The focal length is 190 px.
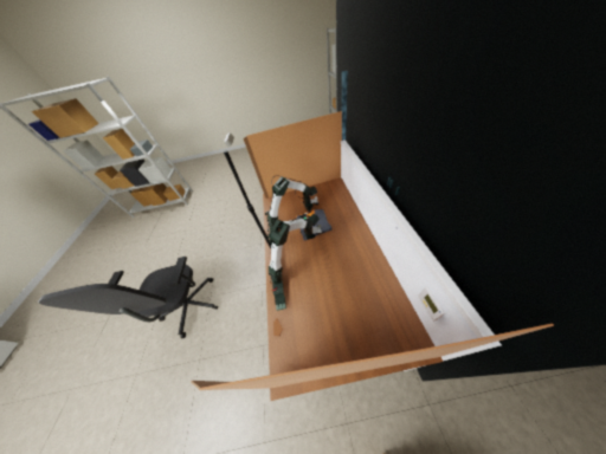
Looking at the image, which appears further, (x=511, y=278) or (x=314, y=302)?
(x=314, y=302)

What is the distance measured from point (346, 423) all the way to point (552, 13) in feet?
6.875

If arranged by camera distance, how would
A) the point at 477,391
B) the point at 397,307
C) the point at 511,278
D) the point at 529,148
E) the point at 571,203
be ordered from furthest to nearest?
the point at 477,391 > the point at 397,307 > the point at 511,278 > the point at 529,148 > the point at 571,203

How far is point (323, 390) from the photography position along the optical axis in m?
1.452

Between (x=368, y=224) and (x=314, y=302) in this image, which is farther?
(x=368, y=224)

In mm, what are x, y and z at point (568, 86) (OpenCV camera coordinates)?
(578, -305, 403)

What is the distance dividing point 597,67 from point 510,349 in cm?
82.6

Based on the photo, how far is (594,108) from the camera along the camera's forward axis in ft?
1.234

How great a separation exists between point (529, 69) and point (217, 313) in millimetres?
2492

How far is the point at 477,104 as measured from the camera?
1.943 feet

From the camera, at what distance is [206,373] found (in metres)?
1.640

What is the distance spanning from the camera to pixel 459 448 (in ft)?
3.868

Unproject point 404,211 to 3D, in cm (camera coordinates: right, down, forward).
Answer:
(62.3, -9.8, 113.9)

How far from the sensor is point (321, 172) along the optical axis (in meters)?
1.910

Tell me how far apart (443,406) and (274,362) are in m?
1.301

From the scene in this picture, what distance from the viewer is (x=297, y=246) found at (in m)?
1.493

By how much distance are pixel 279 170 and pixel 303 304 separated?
1220 millimetres

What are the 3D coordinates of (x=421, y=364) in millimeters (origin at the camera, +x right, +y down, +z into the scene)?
(587, 680, 913)

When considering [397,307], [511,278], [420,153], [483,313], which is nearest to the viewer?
[511,278]

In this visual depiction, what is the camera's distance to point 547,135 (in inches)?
17.79

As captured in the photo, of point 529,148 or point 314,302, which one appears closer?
point 529,148

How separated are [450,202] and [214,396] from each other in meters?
2.150

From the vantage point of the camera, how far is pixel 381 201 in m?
1.175
